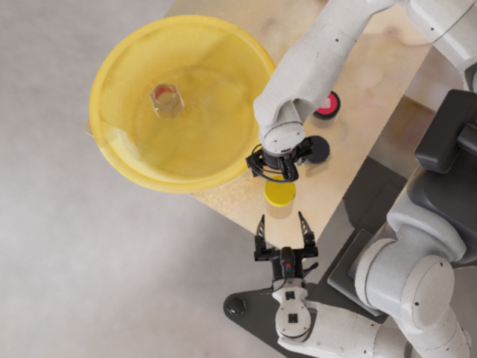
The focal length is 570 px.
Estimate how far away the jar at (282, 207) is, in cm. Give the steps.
Actual span ≈ 6.9 cm
Opposite edges: (265, 207), (293, 208)
Span in pixels = √((293 - 265)² + (208 - 207)²) = 28 px
Distance from the camera = focal length · actual span / span in pixels = 570 · 6.9 / 28 = 140.5 cm
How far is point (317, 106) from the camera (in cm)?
106.3
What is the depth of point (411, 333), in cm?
93.8
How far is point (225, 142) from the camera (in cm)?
151.3
